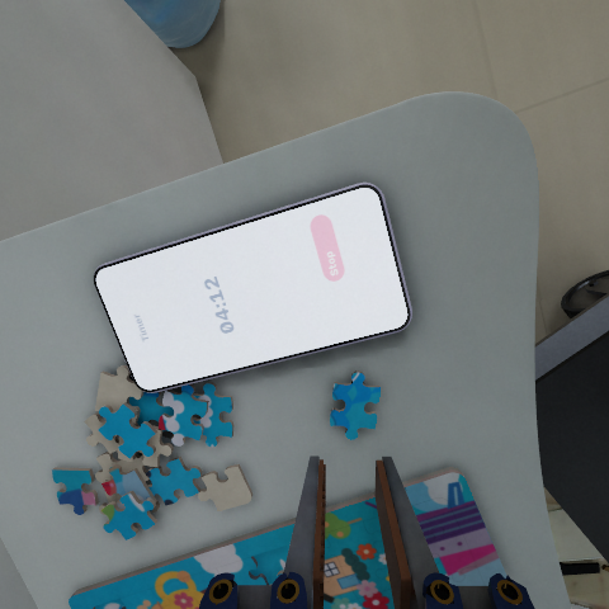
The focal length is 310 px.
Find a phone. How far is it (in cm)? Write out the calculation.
Pixel: (289, 282)
Edge pixels: (110, 324), (398, 252)
Size in pixels = sqrt((398 - 110)^2 + (324 - 252)^2) = 297 px
Actual size: about 16.8 cm
Depth = focal length * actual size / size in pixels = 310 * 16.8 / 297 = 17.5 cm
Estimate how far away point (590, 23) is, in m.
0.779
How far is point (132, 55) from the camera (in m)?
0.580
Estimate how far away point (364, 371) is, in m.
0.183
